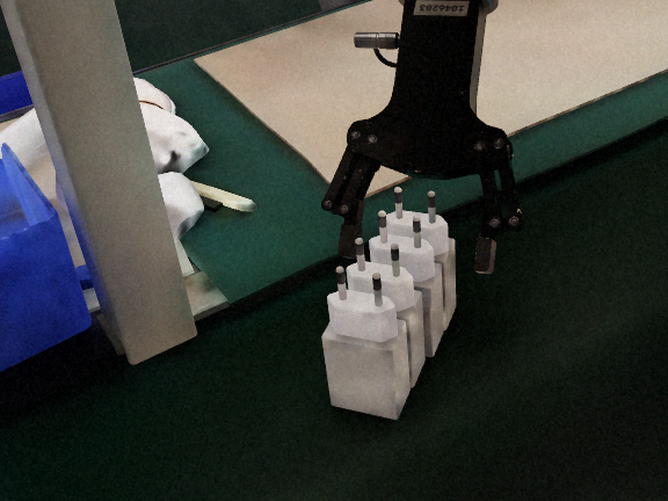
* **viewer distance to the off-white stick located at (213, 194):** 61.3 centimetres
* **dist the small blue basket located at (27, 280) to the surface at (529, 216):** 31.5 centimetres
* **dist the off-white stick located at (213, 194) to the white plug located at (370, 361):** 22.5 centimetres
